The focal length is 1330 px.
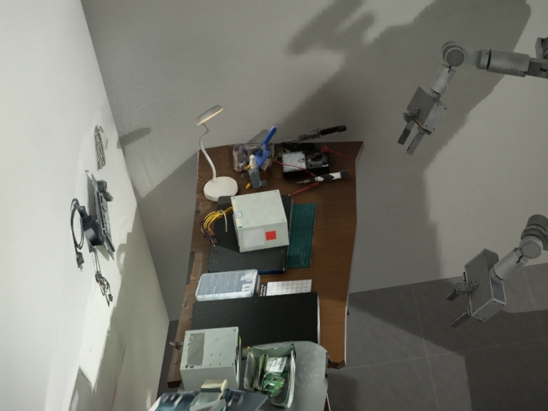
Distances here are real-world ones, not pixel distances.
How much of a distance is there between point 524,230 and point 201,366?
2.837 feet

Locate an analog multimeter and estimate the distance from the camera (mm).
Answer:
(305, 161), 4227 mm

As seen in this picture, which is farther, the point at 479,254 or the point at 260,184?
the point at 260,184

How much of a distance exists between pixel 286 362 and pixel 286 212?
735 millimetres

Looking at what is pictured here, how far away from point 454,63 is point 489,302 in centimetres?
89.5

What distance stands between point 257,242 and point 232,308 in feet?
0.896

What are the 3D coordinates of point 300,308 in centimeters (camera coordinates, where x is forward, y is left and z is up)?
(366.9, -7.2, -28.4)

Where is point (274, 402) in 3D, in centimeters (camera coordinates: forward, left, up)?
(331.2, -0.1, -48.9)

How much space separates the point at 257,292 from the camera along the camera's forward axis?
377.8 centimetres

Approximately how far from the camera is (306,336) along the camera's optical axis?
3.575 m

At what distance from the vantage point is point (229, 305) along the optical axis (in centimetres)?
371.7

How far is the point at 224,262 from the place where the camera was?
3891 millimetres

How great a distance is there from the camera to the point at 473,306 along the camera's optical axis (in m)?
3.336

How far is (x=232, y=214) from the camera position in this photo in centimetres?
401.0

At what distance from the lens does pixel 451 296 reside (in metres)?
3.463

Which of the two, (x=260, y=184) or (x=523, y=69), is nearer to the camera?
(x=523, y=69)

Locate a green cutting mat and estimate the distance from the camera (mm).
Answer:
[306, 220], 4039 mm

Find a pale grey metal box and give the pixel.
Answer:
(253, 225)

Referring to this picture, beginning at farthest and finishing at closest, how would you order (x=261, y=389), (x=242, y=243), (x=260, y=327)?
1. (x=242, y=243)
2. (x=260, y=327)
3. (x=261, y=389)

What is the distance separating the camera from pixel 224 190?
4.192 m
